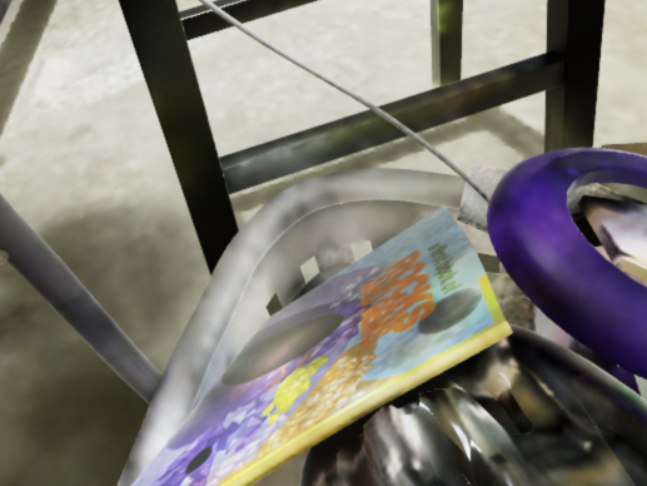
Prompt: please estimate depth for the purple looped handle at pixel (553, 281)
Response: roughly 32.4 cm

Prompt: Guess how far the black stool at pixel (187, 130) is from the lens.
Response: roughly 50.2 cm

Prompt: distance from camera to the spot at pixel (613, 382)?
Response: roughly 30.4 cm

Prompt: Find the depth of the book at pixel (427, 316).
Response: roughly 33.9 cm

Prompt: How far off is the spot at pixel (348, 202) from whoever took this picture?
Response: roughly 57.7 cm

